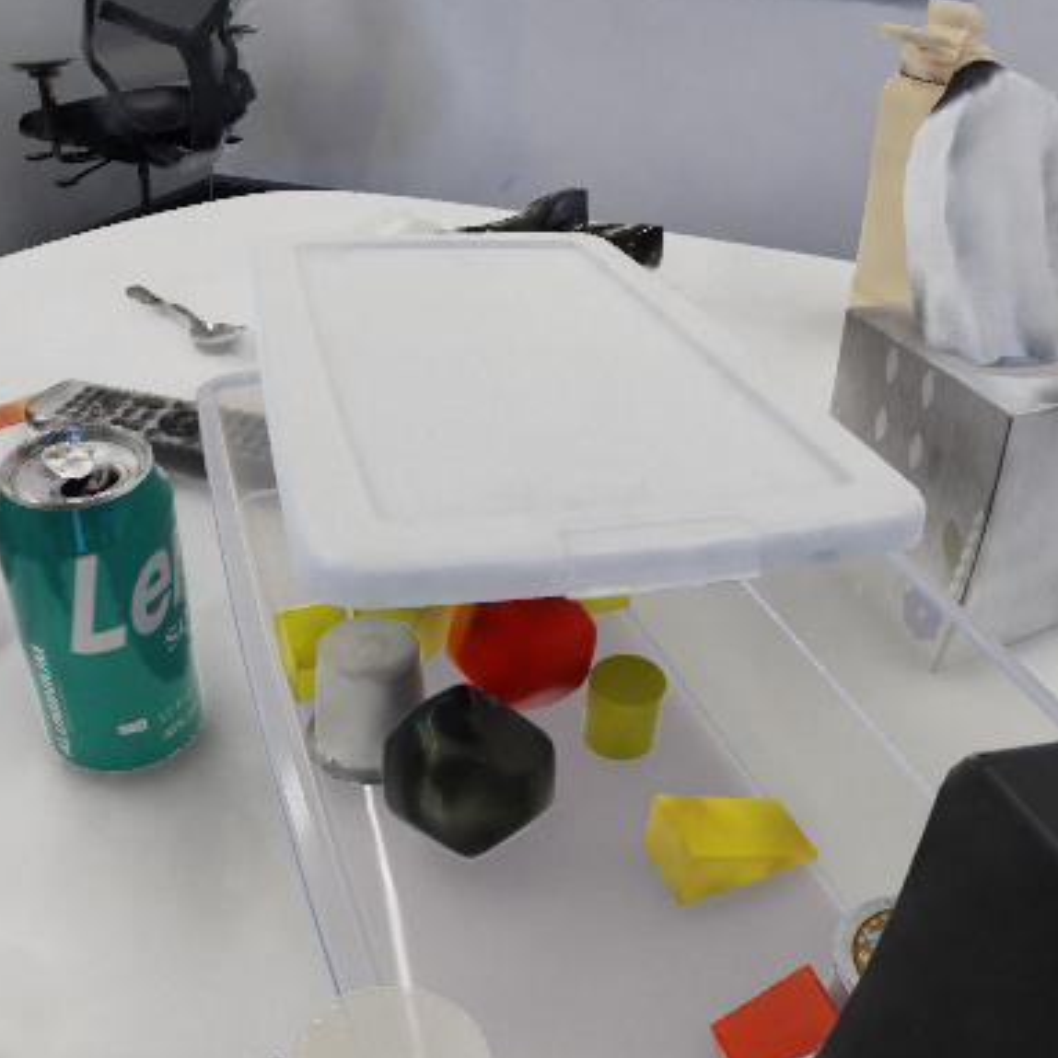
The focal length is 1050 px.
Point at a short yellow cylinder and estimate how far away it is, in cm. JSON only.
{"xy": [611, 708], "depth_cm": 36.1}
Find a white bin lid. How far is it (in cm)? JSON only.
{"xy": [515, 354], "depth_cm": 42.3}
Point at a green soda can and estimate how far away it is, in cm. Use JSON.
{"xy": [84, 617], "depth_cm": 32.2}
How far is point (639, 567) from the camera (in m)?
0.28
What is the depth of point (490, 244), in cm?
56.9
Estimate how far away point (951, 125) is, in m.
0.39
